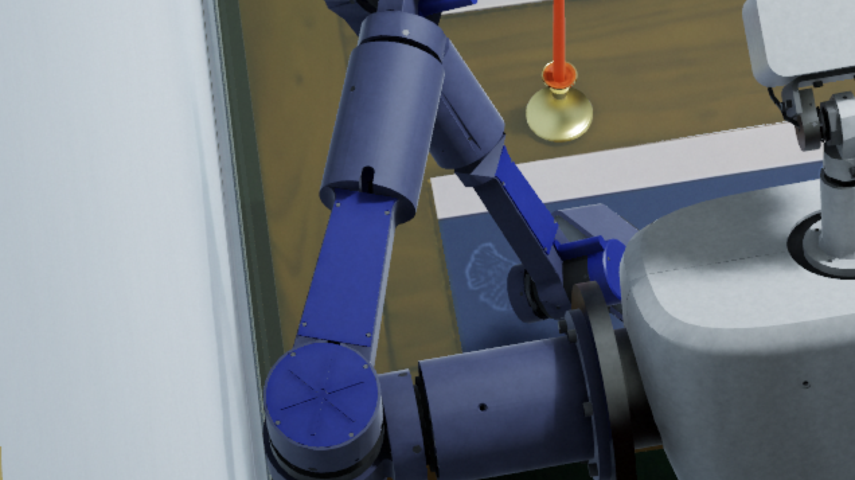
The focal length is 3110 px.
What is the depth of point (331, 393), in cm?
221.1
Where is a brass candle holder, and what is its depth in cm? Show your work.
Pixel: (554, 105)
Edges: (537, 92), (592, 116)
Size in the image = sqrt((592 - 537)^2 + (116 - 92)^2) = 60 px
Real size ≈ 6.1 cm
Distance = focal length * real size / size in the image = 3110 * 6.1 / 60 = 316.2 cm
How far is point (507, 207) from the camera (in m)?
2.54
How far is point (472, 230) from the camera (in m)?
3.01
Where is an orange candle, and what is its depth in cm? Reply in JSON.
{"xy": [559, 12], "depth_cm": 293.6}
